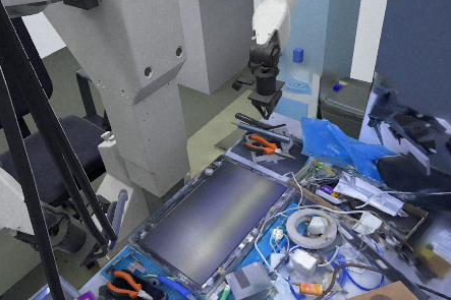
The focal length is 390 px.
How wide is the white tape roll at 293,220, for grasping purposes in inches?
=> 4.6
Depth estimate for the pen shaped screwdriver, please. I need it in inches.
=> 46.8
